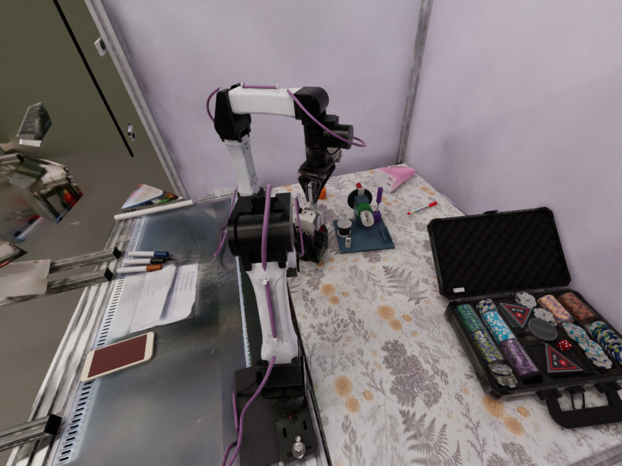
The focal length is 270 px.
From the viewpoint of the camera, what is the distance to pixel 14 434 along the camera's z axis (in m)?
0.535

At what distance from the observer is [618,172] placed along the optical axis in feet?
1.889

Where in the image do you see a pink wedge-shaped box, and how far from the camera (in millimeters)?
(386, 176), 1106 millimeters

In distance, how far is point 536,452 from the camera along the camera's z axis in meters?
0.487

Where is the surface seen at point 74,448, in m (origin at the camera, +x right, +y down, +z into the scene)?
(-0.471, 0.430, 0.530)

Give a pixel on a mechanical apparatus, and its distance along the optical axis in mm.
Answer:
(350, 235), 935 mm

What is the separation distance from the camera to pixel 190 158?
109.4cm

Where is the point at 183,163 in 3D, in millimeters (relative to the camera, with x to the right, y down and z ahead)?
(-528, -287, 1100)

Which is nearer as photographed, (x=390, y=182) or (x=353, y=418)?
(x=353, y=418)

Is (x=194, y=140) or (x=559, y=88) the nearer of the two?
(x=559, y=88)

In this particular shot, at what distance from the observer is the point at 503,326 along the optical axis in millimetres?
608

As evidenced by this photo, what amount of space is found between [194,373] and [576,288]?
39.40 inches

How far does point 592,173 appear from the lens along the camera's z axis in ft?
2.035

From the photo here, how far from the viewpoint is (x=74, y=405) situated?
1.954 ft

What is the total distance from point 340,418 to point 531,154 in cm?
84.2

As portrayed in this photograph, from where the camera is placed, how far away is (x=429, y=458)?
49.0 centimetres

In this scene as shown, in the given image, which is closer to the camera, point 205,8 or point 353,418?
point 353,418

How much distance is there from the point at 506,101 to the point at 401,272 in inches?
23.04

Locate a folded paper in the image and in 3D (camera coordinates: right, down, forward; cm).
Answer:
[162,296], at (-43.7, 18.7, 78.4)

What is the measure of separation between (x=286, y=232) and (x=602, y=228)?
29.96 inches
